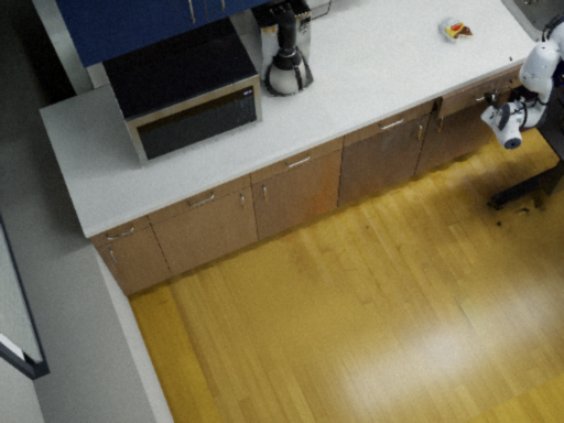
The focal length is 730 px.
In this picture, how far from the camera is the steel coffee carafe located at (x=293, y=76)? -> 9.6 feet.
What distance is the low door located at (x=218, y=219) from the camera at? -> 10.4 feet.
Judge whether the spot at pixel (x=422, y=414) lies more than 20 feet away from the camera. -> No.
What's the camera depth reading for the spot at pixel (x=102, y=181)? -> 9.3 feet.
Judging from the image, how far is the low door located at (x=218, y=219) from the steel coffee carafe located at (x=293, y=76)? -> 2.3 feet.
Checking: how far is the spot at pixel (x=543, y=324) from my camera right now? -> 11.2 feet.
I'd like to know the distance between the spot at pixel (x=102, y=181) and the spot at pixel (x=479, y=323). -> 6.1 feet.
